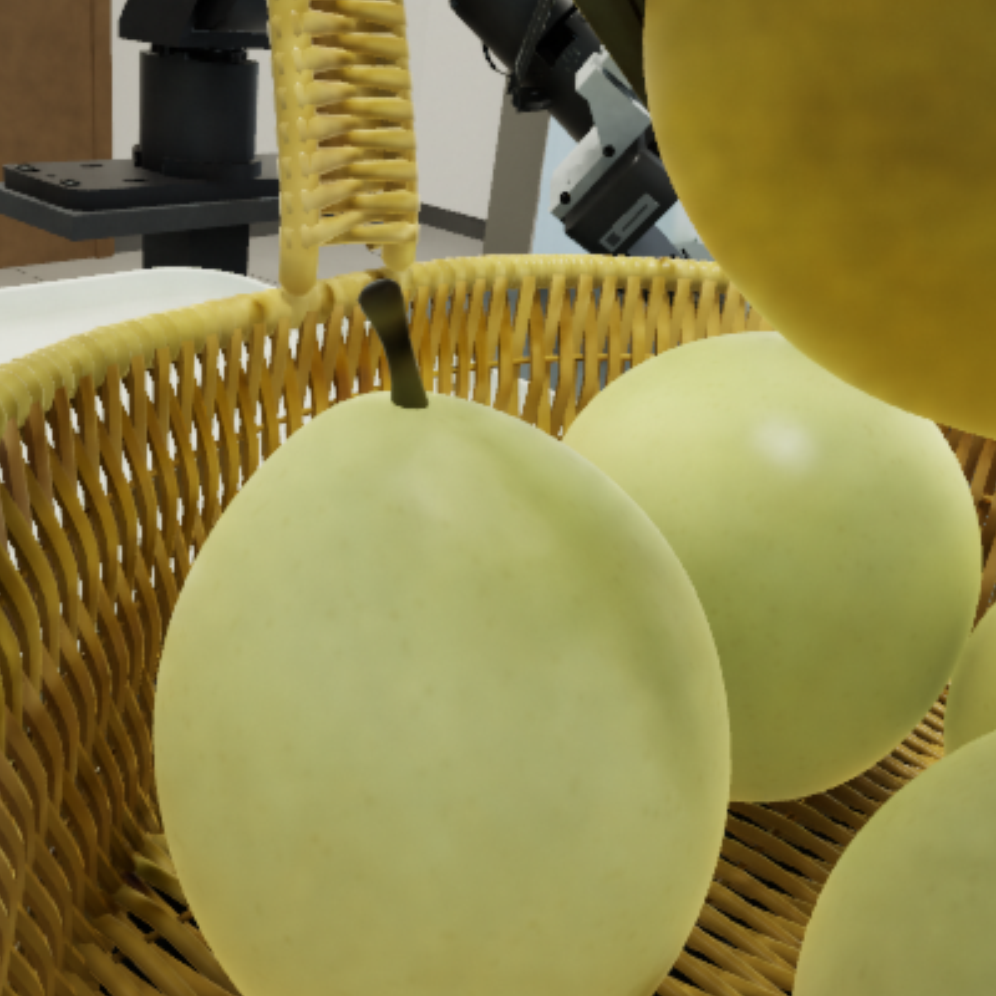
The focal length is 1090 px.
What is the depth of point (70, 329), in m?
0.401
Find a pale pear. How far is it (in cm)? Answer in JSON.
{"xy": [339, 812], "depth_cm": 10.1}
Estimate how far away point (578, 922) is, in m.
0.104
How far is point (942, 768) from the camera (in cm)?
11.1
